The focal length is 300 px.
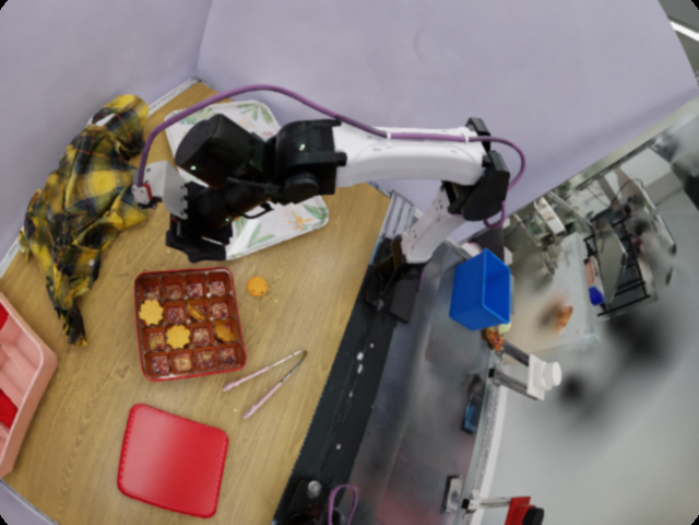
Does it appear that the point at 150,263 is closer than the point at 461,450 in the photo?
Yes

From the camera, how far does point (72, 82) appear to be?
0.305 meters

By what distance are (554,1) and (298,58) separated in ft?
2.020

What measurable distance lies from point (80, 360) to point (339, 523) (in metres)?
0.607

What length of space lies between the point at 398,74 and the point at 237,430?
32.54 inches

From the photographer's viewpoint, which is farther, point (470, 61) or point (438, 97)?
point (438, 97)

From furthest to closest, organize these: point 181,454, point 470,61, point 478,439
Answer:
point 478,439 → point 470,61 → point 181,454

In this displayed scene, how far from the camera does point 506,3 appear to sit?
371 mm

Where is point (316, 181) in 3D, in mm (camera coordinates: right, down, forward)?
(-34, -83, 293)

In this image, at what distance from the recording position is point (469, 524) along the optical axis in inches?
22.79

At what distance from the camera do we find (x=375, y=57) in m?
0.578

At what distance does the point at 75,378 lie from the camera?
33.6 centimetres

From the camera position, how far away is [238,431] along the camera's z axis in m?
0.456

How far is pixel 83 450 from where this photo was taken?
29.2 centimetres

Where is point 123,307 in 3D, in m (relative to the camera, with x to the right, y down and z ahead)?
(-0.415, 0.083, 0.433)

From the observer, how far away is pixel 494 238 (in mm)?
1122

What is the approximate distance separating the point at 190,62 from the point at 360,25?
20.53 inches
